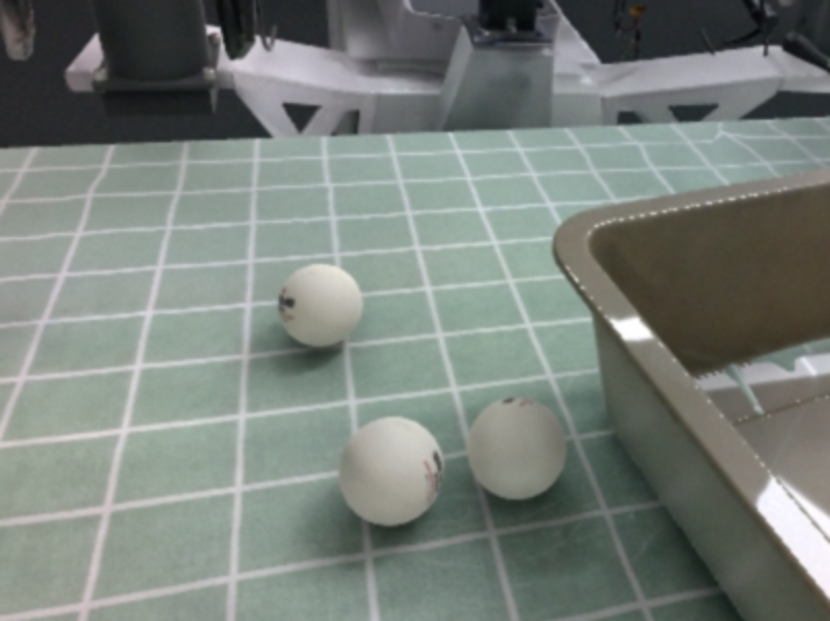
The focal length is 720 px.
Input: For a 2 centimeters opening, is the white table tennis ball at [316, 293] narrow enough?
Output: No
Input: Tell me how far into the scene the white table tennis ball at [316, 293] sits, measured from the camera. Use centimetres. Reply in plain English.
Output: Approximately 33.6 centimeters.
